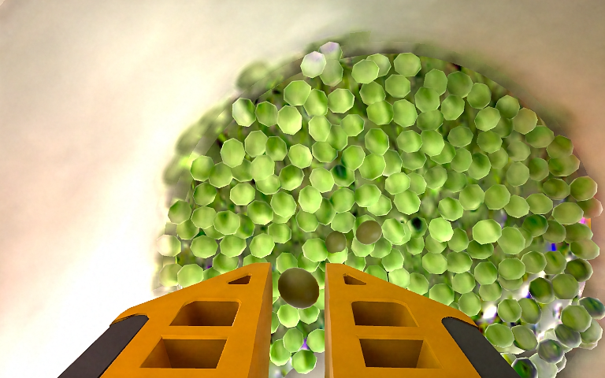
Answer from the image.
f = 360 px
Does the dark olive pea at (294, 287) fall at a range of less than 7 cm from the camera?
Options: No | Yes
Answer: No
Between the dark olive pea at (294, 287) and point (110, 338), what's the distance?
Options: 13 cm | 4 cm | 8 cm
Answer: 4 cm
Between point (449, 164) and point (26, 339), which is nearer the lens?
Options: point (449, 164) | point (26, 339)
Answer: point (26, 339)
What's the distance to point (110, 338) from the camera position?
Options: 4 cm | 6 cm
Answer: 6 cm
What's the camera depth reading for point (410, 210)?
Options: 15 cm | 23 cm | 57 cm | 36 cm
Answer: 15 cm
